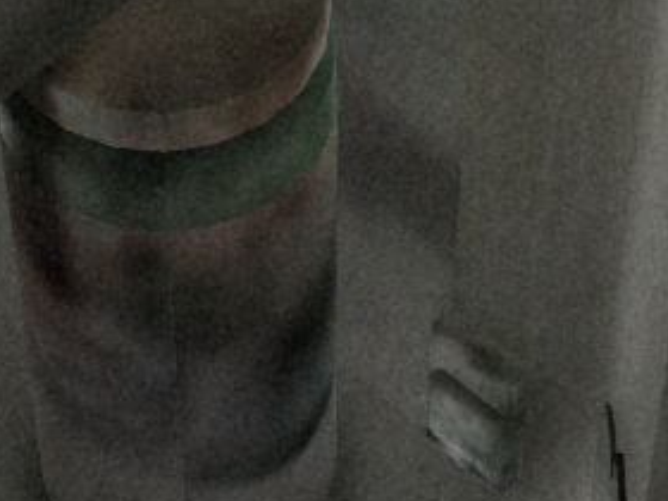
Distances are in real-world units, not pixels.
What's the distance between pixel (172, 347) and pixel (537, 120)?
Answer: 10.4 centimetres
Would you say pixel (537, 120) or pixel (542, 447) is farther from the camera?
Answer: pixel (542, 447)
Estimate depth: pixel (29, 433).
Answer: 72.8 centimetres
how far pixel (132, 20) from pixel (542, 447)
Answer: 12.6 centimetres
